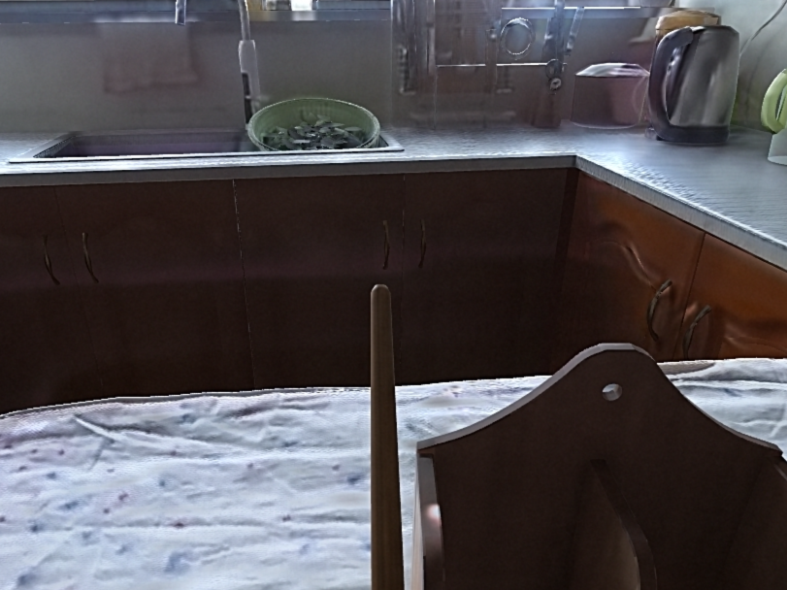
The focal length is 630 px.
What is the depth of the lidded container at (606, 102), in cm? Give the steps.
Physical size ≈ 18.5 cm
Edge pixels: (606, 128), (613, 53)
Apparent size = √((613 - 606)² + (128 - 53)²) = 75 px
Distance = focal length × physical size / apparent size = 630 × 18.5 / 75 = 155.4 cm
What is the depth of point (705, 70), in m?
1.33
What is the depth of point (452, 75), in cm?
155.6
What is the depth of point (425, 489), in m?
0.23
